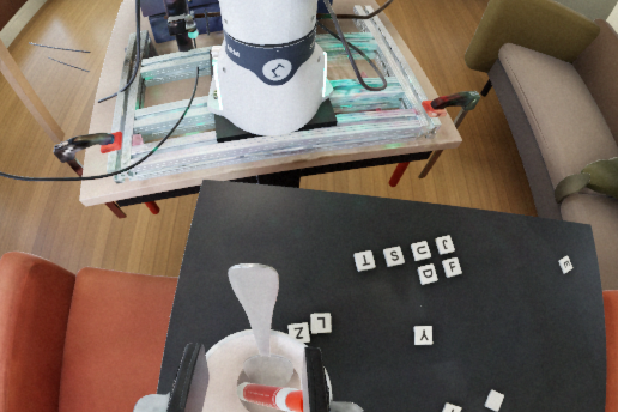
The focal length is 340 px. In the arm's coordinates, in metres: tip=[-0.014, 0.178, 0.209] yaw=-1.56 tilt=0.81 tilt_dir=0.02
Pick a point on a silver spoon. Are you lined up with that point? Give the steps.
Silver spoon: pixel (252, 288)
Going straight down, the gripper lands at: (269, 360)
Gap right in the picture ≈ -0.004 m
Gap up in the picture ≈ 0.035 m
Picture right, in the arm's axes = (cos(yaw), sin(yaw)) = (cos(-1.56), sin(-1.56)) = (0.011, -1.000)
Picture up, in the arm's axes = (-sin(yaw), cos(yaw)) = (1.000, 0.011)
Move = gap right × picture right + gap up × picture up = -0.004 × (0.011, -1.000) + 0.035 × (1.000, 0.011) = (0.035, 0.004) m
New position = tip + move = (-0.014, 0.178) + (0.035, 0.004) = (0.021, 0.182) m
Distance to move = √(0.035² + 0.004²) = 0.035 m
Lined up (within 0.02 m)? 0.035 ≥ 0.02, so no
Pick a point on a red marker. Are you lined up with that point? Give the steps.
Red marker: pixel (256, 393)
Going straight down, the gripper lands at: (269, 360)
Gap right in the picture ≈ -0.009 m
Gap up in the picture ≈ -0.027 m
Picture right, in the arm's axes = (cos(yaw), sin(yaw)) = (cos(-1.56), sin(-1.56)) = (0.011, -1.000)
Picture up, in the arm's axes = (-sin(yaw), cos(yaw)) = (1.000, 0.011)
Move = gap right × picture right + gap up × picture up = -0.009 × (0.011, -1.000) + (-0.027) × (1.000, 0.011) = (-0.027, 0.009) m
New position = tip + move = (-0.014, 0.178) + (-0.027, 0.009) = (-0.041, 0.187) m
Distance to move = √((-0.027)² + 0.009²) = 0.028 m
Lined up (within 0.02 m)? 0.028 ≥ 0.02, so no
